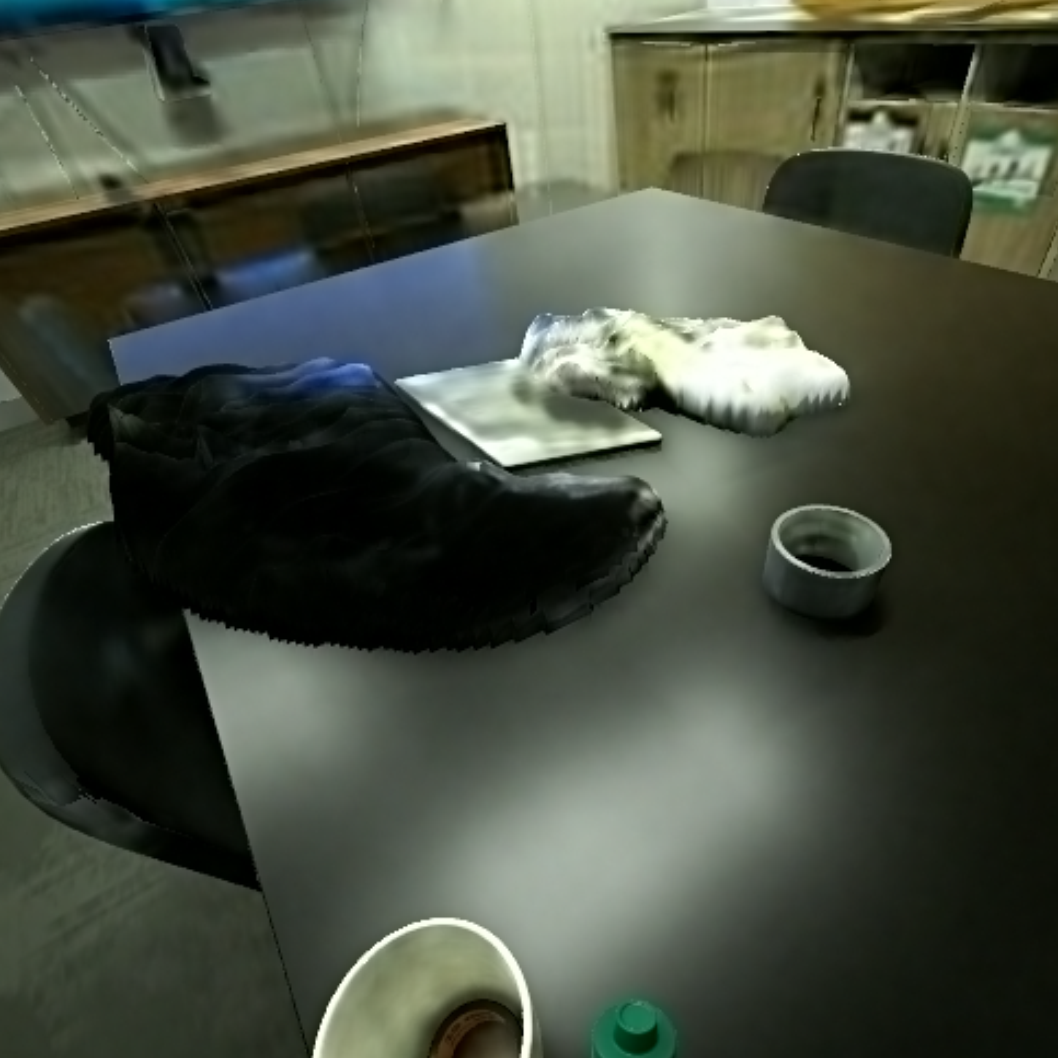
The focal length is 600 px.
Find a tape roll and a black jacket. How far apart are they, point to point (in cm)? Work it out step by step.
Tape roll: at (813, 603), depth ~ 47.1 cm
Black jacket: at (253, 498), depth ~ 55.8 cm
Gap across the image ~ 50.1 cm
Depth gap = 55.8 - 47.1 = 8.7 cm
Total distance = sqrt(gap across the image**2 + depth gap**2) = sqrt(50.1**2 + 8.7**2) = 50.8 cm
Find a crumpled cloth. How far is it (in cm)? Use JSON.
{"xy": [750, 364], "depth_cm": 66.5}
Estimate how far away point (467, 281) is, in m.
1.109
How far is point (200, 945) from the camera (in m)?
1.032
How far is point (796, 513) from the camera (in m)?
0.496
